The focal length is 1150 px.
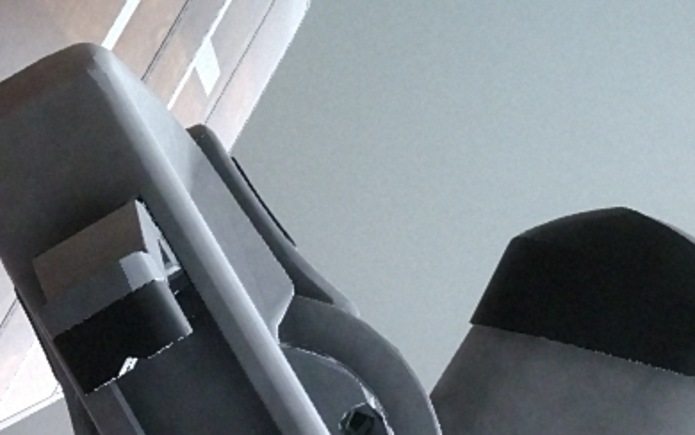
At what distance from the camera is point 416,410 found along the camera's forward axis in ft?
0.95

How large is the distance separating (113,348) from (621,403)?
215 mm

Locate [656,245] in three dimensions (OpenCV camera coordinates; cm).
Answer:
(9.6, 0.8, 36.1)

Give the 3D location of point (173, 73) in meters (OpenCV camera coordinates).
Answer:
(-0.132, -0.109, 0.863)

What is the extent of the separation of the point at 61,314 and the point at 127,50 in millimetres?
524

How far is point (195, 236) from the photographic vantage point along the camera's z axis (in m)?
0.21

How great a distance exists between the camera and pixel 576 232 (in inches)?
14.60

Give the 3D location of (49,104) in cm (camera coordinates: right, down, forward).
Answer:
(-5.6, -2.1, 21.4)

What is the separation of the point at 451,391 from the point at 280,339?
0.10m

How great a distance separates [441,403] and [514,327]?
35 mm

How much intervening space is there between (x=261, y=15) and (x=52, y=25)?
27.13 inches

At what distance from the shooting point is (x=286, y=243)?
0.958 ft

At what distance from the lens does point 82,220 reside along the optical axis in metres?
0.21

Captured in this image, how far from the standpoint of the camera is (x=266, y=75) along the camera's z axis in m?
1.58

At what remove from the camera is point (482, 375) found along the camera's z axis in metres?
0.37

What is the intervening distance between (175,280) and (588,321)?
17.2 centimetres

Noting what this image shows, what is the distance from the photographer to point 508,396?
35.6 cm

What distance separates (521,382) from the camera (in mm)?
355
